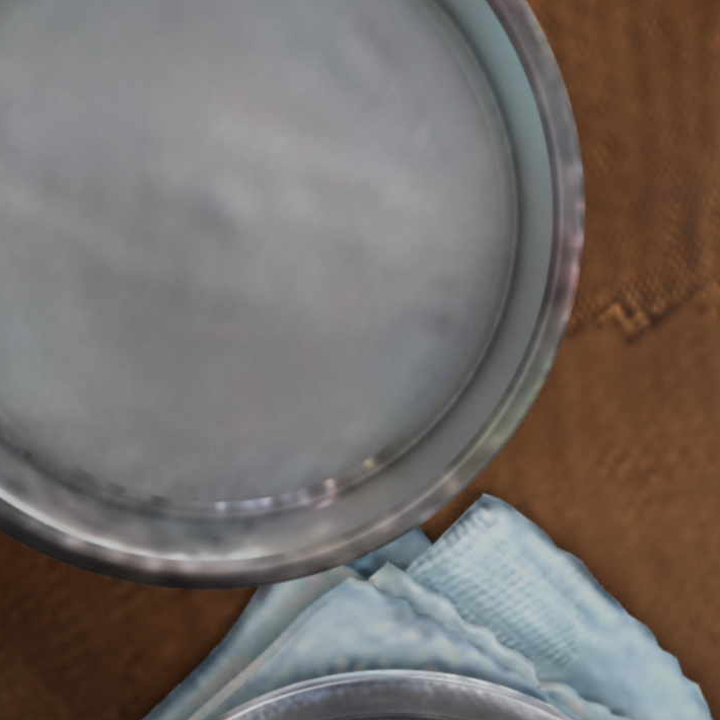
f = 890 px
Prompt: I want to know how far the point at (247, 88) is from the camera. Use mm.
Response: Looks like 80 mm.

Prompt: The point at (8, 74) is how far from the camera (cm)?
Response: Around 8.0 cm.

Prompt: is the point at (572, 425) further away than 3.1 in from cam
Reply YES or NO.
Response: YES.

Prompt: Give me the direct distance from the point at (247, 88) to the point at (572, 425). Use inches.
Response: ~3.1 in

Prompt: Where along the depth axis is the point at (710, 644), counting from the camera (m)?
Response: The camera is 0.143 m from the point at (710, 644).

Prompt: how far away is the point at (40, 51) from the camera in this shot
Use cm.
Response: Looks like 8.0 cm.

